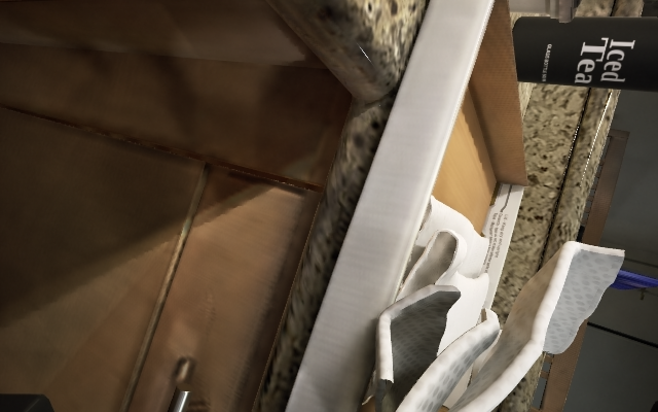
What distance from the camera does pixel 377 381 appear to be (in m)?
0.17

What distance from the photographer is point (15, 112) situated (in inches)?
20.86

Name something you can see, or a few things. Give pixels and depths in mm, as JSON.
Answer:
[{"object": "chair", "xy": [619, 144], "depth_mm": 1477}, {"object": "white towel", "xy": [494, 377], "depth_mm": 158}]

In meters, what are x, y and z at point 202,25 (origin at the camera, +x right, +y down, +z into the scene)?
(-0.098, -0.140, 0.316)

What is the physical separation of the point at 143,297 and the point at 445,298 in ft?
0.88

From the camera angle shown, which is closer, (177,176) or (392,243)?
(392,243)

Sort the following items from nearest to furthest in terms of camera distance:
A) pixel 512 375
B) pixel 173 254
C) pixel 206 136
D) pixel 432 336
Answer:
pixel 512 375
pixel 432 336
pixel 173 254
pixel 206 136

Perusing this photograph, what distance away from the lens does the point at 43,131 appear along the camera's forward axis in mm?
487

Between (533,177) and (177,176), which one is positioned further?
(533,177)

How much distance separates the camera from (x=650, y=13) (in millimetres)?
936

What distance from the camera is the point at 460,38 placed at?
230 mm

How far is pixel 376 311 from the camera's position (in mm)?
209

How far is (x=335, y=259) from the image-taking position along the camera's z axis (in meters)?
0.24

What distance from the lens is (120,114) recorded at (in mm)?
440

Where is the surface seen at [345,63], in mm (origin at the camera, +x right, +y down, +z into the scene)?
(9, -73, 210)

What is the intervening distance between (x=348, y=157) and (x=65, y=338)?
0.33 meters

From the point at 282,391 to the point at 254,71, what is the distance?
0.852 ft

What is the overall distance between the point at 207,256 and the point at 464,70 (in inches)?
9.18
